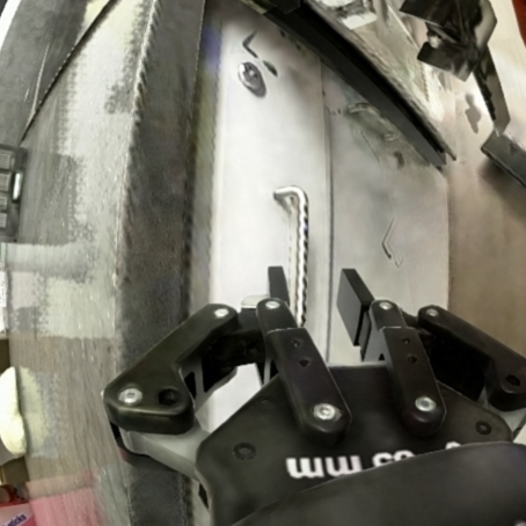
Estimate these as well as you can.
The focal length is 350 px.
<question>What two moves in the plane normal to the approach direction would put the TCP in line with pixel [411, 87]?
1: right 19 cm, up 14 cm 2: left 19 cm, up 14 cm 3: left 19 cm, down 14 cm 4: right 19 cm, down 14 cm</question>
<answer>1: right 19 cm, up 14 cm</answer>
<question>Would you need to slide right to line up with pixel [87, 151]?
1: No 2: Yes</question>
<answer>1: No</answer>
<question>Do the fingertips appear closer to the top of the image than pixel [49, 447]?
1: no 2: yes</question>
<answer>2: yes</answer>
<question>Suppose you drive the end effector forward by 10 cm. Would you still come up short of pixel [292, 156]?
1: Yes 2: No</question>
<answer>1: Yes</answer>
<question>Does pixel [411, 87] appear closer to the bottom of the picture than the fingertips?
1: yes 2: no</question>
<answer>2: no</answer>
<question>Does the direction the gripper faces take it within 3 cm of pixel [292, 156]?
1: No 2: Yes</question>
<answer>1: No</answer>
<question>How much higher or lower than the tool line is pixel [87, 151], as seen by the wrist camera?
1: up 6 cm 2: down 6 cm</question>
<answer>1: up 6 cm</answer>
